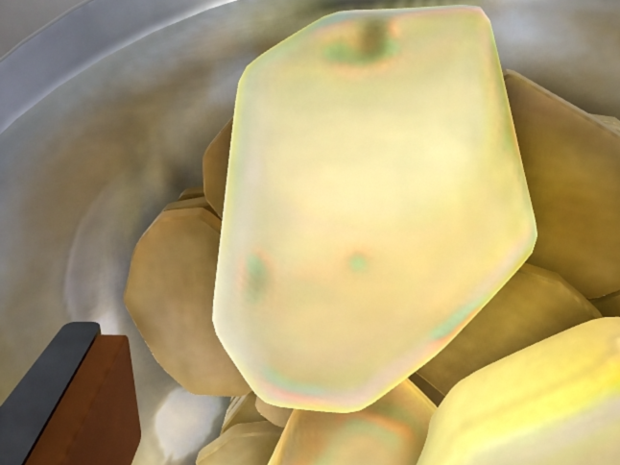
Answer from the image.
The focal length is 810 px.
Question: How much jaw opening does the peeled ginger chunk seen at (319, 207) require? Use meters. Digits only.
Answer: 0.046

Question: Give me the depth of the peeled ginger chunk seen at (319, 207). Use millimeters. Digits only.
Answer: 118

